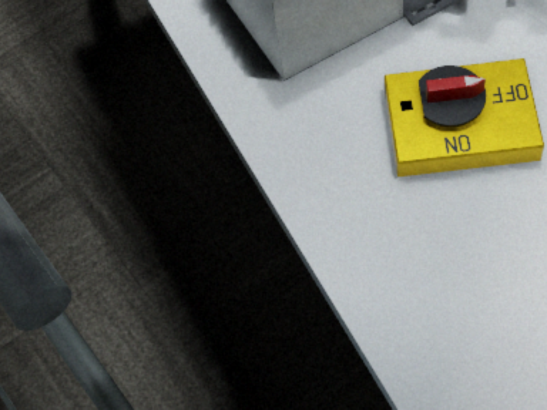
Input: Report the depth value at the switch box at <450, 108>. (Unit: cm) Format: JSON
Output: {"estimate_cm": 112.9}
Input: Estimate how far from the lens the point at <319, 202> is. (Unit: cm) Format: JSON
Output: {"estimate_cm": 114.0}
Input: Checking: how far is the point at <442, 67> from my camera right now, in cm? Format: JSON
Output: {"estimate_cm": 115.2}
